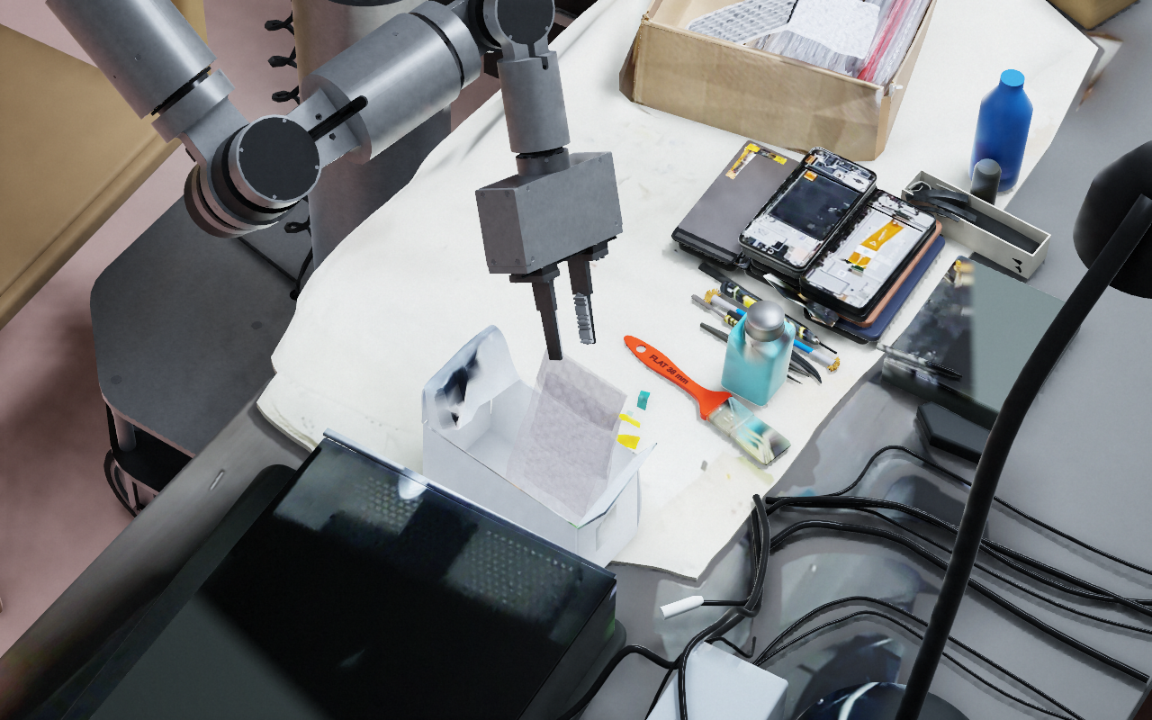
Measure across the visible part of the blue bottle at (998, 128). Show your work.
Real size ≈ 5.1 cm
Edge pixels: (976, 124), (1027, 134)
Size in the image = √((1027 - 976)² + (134 - 124)²) = 52 px
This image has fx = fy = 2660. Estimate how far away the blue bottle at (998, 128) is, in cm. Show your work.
Distance from the camera = focal length × real size / size in the image = 2660 × 5.1 / 52 = 260.9 cm
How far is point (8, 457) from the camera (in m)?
3.416
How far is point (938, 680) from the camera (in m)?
2.323
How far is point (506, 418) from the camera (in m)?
2.467
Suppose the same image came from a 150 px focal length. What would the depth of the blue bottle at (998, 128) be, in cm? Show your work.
Distance from the camera = focal length × real size / size in the image = 150 × 5.1 / 52 = 14.7 cm
